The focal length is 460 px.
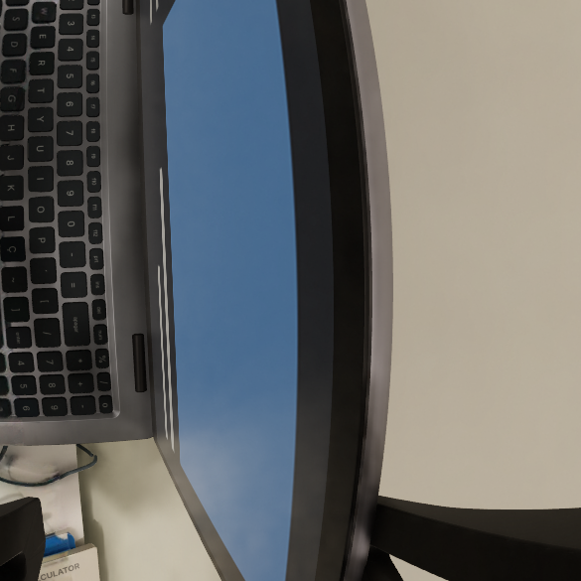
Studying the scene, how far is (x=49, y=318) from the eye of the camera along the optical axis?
0.253m

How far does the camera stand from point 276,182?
99 millimetres

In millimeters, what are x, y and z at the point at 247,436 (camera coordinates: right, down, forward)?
(-11, 42, 128)

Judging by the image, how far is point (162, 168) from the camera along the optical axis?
20.3cm

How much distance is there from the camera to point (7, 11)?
0.210 m

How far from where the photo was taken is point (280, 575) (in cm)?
11.0

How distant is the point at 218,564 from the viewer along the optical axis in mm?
163

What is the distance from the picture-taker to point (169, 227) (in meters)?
0.199

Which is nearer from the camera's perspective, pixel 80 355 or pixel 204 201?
pixel 204 201

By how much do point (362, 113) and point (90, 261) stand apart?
9.03 inches

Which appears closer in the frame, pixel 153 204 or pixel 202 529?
pixel 202 529

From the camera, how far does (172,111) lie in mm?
178

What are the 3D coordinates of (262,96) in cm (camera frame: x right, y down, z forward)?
(-0.5, -4.5, 10.0)

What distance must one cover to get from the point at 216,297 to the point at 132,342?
0.503 ft

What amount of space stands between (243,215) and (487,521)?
0.298ft

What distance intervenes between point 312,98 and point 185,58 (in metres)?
0.099

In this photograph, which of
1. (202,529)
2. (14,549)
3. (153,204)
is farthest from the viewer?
(153,204)
